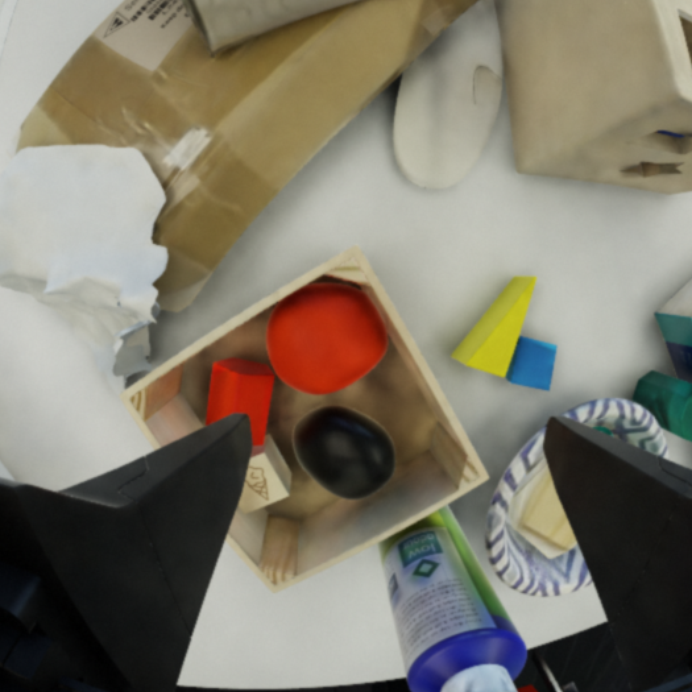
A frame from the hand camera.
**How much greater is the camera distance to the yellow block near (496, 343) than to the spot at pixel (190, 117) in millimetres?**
49 millimeters

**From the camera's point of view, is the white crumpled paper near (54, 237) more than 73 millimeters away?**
yes

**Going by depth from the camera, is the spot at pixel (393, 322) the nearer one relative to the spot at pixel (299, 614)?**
yes

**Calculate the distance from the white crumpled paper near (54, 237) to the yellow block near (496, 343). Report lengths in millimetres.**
236 millimeters

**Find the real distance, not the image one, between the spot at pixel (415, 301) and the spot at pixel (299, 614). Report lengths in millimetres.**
241 millimeters

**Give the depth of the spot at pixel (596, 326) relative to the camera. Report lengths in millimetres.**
255 millimeters

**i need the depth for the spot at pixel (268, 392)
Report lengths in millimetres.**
222 millimeters

